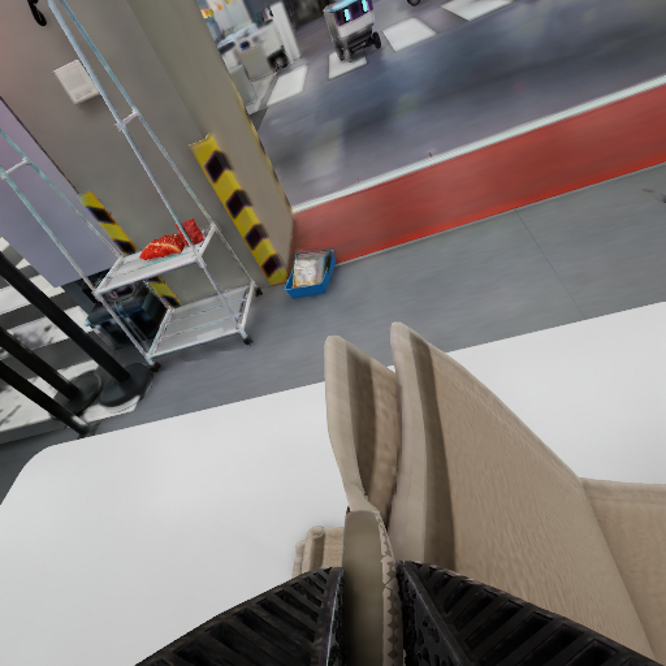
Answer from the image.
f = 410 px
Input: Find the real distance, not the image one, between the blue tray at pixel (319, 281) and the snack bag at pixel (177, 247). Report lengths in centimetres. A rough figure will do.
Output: 67cm.
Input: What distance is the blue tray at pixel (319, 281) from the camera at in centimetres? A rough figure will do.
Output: 204cm.
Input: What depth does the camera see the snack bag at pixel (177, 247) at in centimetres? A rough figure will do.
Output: 185cm.
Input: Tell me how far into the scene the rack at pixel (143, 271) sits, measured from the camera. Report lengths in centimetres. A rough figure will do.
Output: 184cm.
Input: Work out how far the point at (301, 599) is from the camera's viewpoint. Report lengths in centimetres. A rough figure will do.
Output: 6cm.
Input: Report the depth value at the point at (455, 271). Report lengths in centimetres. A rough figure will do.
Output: 181cm.
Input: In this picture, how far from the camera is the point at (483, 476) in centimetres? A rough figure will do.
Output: 14cm.
